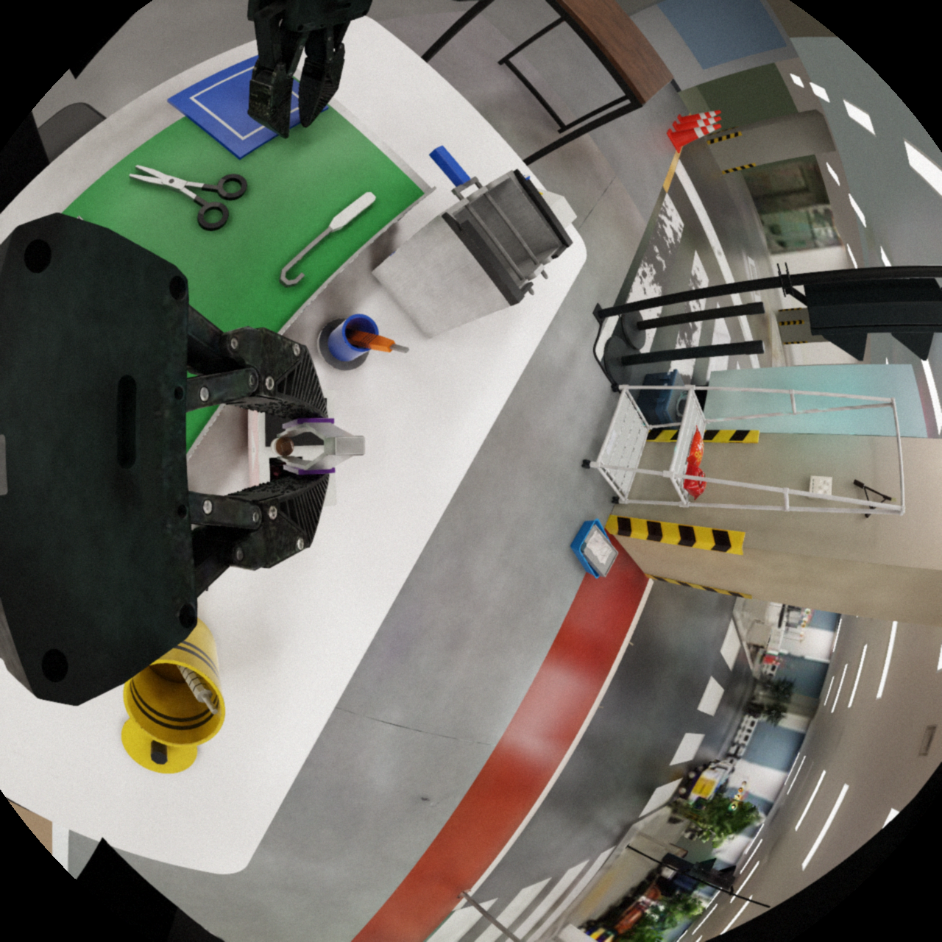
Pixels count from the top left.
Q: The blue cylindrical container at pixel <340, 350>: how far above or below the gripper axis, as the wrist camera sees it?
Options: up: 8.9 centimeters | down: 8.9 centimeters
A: up: 8.9 centimeters
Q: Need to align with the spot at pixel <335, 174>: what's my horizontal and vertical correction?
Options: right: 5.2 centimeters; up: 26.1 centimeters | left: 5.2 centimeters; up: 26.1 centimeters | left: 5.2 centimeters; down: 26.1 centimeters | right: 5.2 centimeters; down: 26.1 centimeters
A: left: 5.2 centimeters; up: 26.1 centimeters
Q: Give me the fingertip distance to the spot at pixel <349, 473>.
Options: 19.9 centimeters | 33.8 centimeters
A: 19.9 centimeters
